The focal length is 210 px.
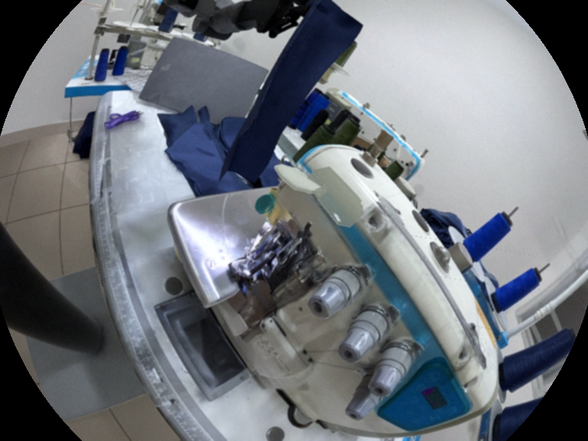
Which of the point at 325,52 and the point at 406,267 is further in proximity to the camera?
the point at 325,52

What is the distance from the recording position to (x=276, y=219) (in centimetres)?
17.4

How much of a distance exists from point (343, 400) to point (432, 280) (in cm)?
14.6

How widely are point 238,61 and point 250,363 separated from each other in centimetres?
69.2

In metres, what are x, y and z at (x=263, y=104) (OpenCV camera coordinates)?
(-0.043, -0.165, 0.267)

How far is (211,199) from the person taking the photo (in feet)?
0.765

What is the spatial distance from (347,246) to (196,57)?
2.115 ft

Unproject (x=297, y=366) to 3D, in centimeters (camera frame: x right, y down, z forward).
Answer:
(0.3, 12.9, 15.6)

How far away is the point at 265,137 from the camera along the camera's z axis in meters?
0.314

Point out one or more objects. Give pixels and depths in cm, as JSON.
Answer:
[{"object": "grey laptop", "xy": [174, 74], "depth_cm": 42.5}, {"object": "thread stand", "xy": [156, 34], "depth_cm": 39.0}]

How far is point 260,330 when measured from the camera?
0.170 m

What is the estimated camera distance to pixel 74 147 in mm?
862

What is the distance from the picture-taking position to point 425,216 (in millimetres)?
647

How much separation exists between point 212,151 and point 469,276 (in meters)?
0.608

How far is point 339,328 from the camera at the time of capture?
0.142 m

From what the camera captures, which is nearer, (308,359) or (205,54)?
(308,359)

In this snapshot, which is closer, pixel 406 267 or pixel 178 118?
pixel 406 267

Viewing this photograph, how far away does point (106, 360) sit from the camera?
0.356 m
